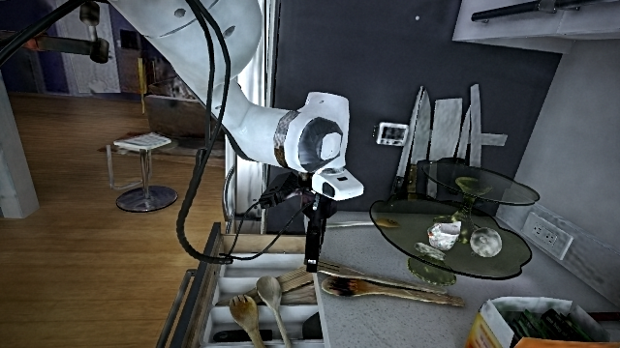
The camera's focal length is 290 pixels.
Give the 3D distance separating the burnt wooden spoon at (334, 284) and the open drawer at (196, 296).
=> 282mm
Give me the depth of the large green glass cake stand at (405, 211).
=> 687mm
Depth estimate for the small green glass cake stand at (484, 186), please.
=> 571mm
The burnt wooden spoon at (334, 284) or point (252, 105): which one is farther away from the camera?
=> the burnt wooden spoon at (334, 284)
